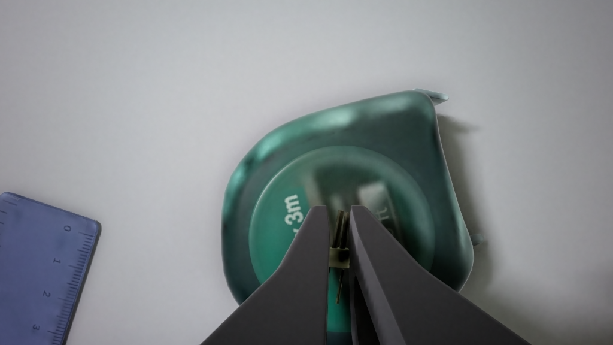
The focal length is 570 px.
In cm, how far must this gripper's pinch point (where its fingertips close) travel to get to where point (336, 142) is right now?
2.3

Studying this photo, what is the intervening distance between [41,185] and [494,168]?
13.4 centimetres

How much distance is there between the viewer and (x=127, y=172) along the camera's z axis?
0.552 feet

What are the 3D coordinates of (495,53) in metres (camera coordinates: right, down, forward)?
(0.056, -0.035, 0.167)

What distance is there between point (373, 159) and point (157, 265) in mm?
76

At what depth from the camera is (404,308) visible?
7.1cm

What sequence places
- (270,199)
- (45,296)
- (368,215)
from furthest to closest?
(45,296), (270,199), (368,215)

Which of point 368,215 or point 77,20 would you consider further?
point 77,20

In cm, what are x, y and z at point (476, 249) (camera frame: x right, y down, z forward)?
(5.0, 2.3, 16.8)

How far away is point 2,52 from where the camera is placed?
6.61 inches

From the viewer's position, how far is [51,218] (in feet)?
0.545

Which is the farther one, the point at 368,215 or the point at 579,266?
the point at 579,266

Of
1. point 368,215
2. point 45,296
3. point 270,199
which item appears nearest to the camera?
point 368,215

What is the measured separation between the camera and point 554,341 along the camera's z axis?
0.168 meters

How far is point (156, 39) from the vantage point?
0.167 metres

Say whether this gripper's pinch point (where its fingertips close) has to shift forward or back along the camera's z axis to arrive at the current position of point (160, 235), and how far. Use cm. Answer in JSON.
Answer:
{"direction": "forward", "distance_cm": 4.8}

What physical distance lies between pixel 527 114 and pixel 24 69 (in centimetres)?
14.9

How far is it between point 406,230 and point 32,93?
117 mm

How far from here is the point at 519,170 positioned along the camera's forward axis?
0.168 metres

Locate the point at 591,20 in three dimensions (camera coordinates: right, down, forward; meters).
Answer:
(0.084, -0.045, 0.167)

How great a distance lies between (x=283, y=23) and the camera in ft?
0.549

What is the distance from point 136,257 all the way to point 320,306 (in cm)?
11.0

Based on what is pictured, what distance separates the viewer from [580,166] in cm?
16.7

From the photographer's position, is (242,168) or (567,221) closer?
(242,168)

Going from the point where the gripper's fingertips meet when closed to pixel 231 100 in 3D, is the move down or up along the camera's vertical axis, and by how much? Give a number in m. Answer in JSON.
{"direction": "up", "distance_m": 0.033}

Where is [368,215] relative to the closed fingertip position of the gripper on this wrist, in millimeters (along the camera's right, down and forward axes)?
(5, -4, -12)

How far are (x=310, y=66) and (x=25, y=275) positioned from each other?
0.341 feet
